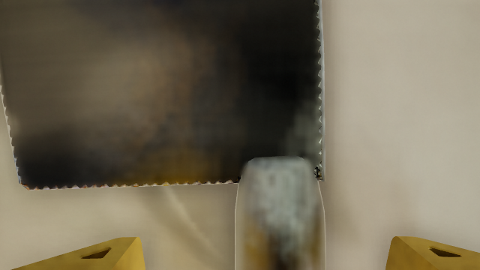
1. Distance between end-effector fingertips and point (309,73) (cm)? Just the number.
4.5
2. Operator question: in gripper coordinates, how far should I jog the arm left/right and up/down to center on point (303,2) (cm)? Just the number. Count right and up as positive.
[0.8, 5.7]
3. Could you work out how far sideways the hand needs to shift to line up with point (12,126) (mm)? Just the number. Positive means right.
-65
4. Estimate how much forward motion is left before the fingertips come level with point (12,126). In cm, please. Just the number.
1.5
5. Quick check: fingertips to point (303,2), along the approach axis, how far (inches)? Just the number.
0.7
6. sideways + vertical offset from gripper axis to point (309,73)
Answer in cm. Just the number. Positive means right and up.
[0.9, 4.2]
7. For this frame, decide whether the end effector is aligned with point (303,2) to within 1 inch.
No
